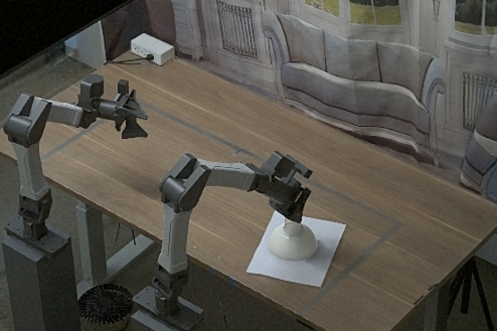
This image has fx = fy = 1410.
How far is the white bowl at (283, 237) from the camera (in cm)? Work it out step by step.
Real size ≈ 13.6 cm
Edges: (268, 242), (316, 242)
Size in pixels = 316 - 268 = 48 px
Distance = focal length * real size / size in pixels = 1410 * 13.6 / 48 = 399.5 cm
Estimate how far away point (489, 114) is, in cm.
400.5
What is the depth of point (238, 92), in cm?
464.7
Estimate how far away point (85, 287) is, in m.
5.126
